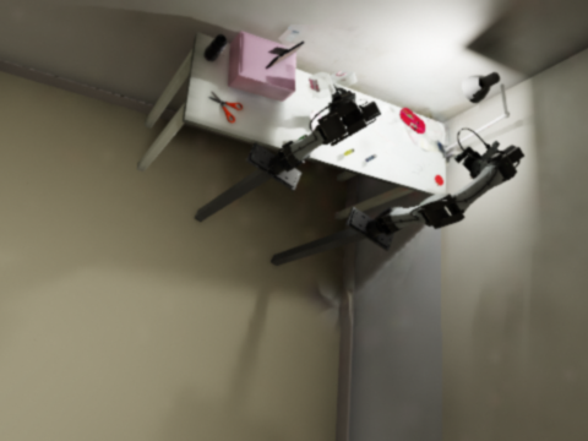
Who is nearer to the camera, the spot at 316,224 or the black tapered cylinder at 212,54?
The black tapered cylinder at 212,54, I think.
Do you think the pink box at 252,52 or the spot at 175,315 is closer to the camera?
The pink box at 252,52, it seems.
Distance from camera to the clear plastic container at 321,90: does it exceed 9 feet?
no
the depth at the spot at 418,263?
Its depth is about 8.1 feet.
